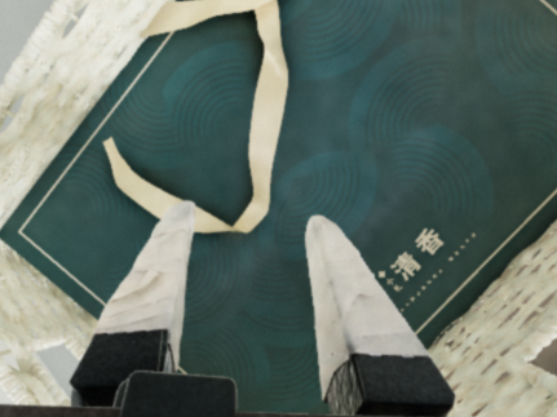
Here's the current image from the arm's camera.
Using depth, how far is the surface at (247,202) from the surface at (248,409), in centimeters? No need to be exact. 13 cm
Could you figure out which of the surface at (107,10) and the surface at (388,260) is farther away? The surface at (388,260)
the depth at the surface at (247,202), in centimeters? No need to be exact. 21 cm
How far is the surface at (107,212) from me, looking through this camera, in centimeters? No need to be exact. 20 cm
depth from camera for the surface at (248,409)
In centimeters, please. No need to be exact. 21 cm
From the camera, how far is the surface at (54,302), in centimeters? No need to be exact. 20 cm
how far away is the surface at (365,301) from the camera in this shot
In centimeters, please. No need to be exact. 9 cm
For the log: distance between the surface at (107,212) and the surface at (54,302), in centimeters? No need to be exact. 7 cm
